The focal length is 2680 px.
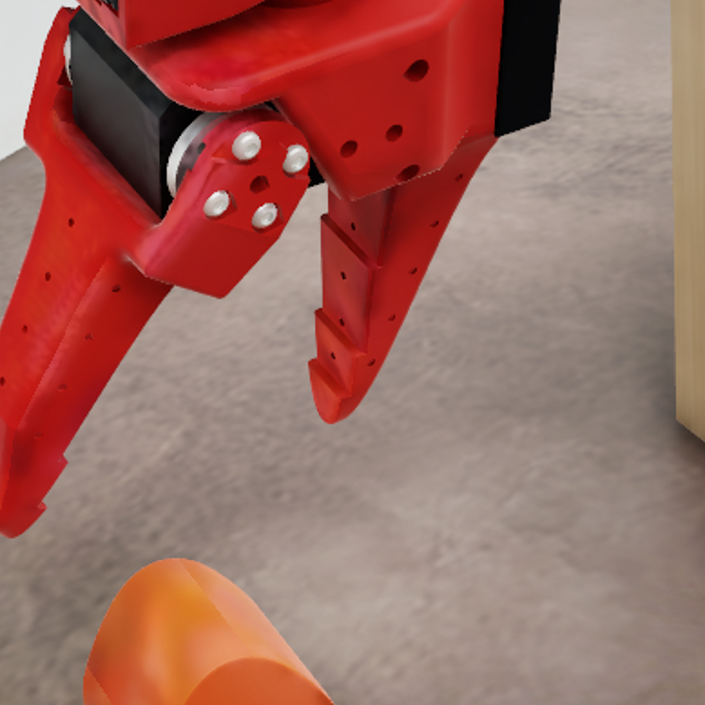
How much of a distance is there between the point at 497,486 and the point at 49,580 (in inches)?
3.79

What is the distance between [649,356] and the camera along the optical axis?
60.8cm

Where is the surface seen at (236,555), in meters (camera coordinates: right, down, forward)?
(-0.024, 0.042, 0.552)

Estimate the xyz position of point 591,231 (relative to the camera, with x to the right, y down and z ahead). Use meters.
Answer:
(0.059, -0.030, 0.662)

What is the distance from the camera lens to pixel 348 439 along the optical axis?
23.13 inches

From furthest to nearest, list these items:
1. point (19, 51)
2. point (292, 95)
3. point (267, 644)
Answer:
point (19, 51) > point (267, 644) > point (292, 95)

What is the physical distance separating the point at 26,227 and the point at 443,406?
0.144 metres

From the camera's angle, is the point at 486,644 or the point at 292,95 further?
the point at 486,644

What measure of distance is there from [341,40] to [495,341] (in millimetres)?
231

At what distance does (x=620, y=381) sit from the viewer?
1.968ft

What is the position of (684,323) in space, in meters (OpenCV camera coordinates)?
(0.070, -0.006, 0.565)

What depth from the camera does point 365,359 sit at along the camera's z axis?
1.521 ft

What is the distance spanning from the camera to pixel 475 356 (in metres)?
0.614

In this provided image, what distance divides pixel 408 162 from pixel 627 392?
0.192 metres

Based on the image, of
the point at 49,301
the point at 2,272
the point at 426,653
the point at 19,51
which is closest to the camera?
the point at 49,301

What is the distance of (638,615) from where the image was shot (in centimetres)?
52.5

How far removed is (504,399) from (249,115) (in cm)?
21.3

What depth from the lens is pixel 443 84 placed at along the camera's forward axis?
1.343 feet

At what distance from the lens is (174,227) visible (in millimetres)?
396

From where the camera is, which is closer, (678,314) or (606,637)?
(606,637)

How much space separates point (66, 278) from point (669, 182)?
0.295 metres

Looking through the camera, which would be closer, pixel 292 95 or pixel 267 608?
pixel 292 95

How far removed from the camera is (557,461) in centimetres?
57.4
